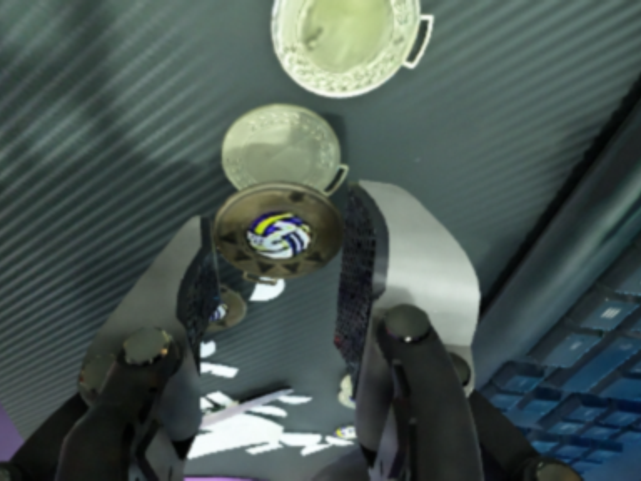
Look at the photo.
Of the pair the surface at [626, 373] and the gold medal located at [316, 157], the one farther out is the surface at [626, 373].
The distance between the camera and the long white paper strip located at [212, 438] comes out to 0.295 metres.
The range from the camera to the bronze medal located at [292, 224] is 0.129 metres.
